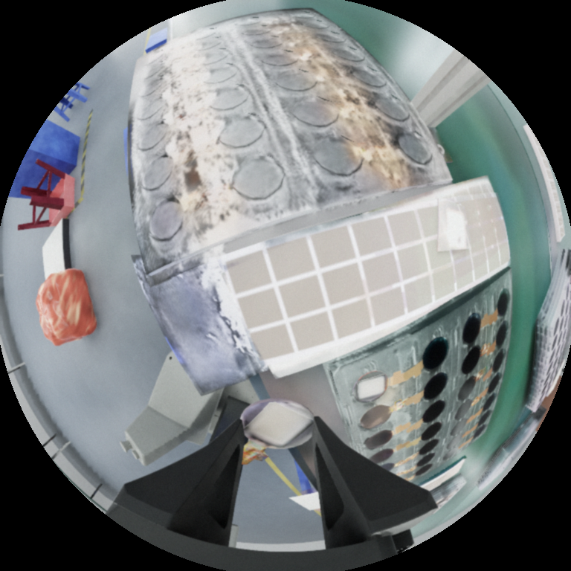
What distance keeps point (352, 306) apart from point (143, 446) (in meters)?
0.66

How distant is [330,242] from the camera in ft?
0.46

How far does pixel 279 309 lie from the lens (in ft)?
0.48

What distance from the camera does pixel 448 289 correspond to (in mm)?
144

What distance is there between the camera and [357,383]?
0.593ft

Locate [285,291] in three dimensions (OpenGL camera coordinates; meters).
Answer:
(0.000, -0.005, -0.146)

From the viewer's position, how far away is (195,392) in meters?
0.55

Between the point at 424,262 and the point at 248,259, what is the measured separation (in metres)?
0.14

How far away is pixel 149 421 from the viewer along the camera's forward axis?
1.408ft

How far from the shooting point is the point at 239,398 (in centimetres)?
72.4

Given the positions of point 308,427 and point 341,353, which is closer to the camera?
point 308,427

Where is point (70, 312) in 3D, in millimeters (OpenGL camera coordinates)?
(-1324, -167, -713)

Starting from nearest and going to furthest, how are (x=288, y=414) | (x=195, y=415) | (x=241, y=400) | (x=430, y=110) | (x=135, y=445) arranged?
(x=288, y=414) → (x=430, y=110) → (x=135, y=445) → (x=195, y=415) → (x=241, y=400)

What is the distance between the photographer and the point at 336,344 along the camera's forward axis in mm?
151

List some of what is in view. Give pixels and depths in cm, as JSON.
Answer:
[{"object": "dark grey tray", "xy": [399, 355], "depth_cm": 17.7}]

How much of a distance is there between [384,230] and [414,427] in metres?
0.27

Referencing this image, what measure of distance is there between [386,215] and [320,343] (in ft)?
0.37

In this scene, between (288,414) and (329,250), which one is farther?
(329,250)
